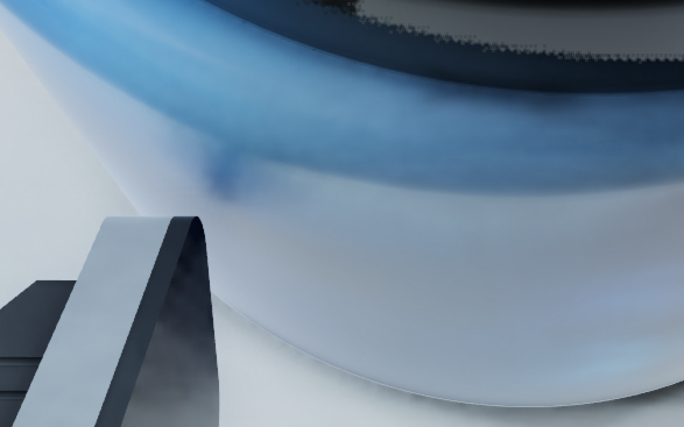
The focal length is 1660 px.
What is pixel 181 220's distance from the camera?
0.412 feet

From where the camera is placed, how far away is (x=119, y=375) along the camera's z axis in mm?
108

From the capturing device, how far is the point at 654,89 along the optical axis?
0.098m

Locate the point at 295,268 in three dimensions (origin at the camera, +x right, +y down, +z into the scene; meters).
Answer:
(-0.004, 0.005, 0.139)

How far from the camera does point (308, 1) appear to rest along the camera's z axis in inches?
3.66

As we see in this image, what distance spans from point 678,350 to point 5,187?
80mm

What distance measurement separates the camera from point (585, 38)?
9.1 cm

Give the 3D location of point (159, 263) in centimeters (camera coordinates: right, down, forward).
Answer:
(-1.3, 0.4, 12.0)

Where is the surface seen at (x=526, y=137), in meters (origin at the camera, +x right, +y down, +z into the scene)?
(0.011, -0.005, 0.100)

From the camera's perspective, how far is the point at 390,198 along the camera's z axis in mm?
107

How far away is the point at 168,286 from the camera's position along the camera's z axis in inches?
4.61

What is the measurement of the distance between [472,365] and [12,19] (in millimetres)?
65

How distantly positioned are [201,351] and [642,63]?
49mm

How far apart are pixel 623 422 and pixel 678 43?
0.095 metres

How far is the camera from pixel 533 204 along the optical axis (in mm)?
105

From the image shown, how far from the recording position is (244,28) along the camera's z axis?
0.336ft
